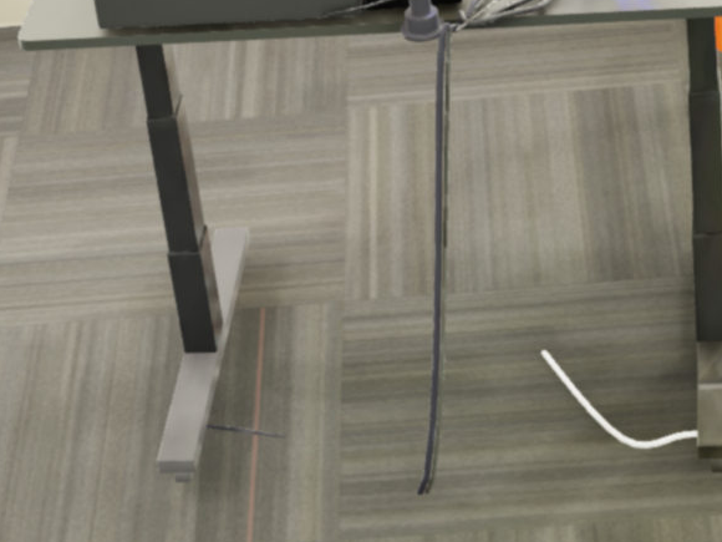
The distance separating the surface at (557, 39) and the surface at (77, 494) is roughly 1.49 m.
The distance separating the surface at (138, 160) and the surface at (594, 527) is roughly 1.34 m.
The distance separating the surface at (374, 312) and the surface at (497, 414) is roughly 0.35 m.
The camera is separated from the surface at (77, 494) by 4.18 m.
In this image, the depth of the surface at (138, 160) is roughly 4.96 m.
For the surface at (497, 414) versus the surface at (557, 39), closer to the camera is the surface at (497, 414).
Along the camera's viewing axis, the surface at (594, 527) is 4.00 m out.
Looking through the camera, the surface at (374, 312) is about 4.50 m away.
